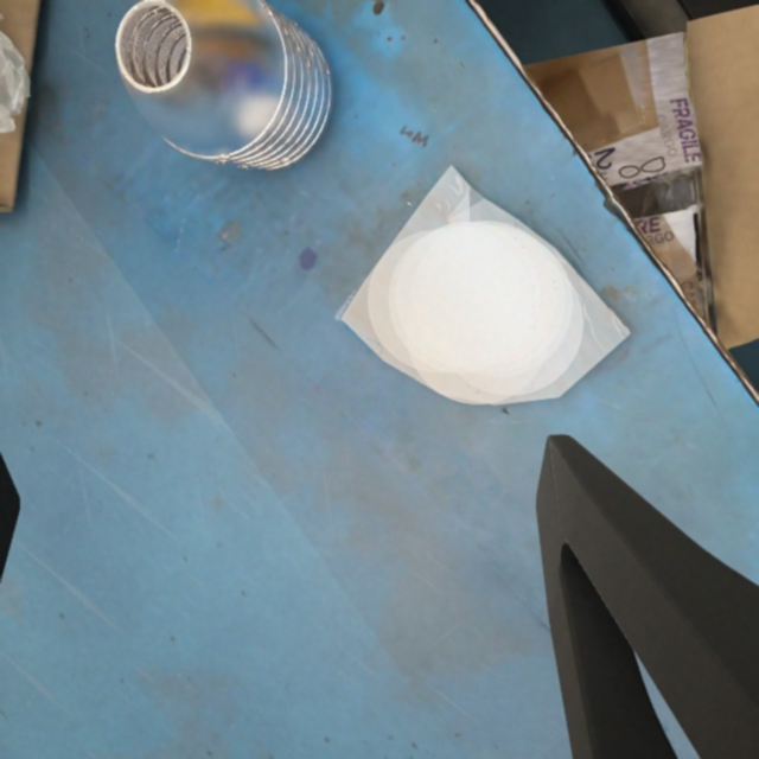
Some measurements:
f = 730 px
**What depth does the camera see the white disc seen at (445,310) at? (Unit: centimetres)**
33.9

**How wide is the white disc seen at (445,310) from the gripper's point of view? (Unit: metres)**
0.067

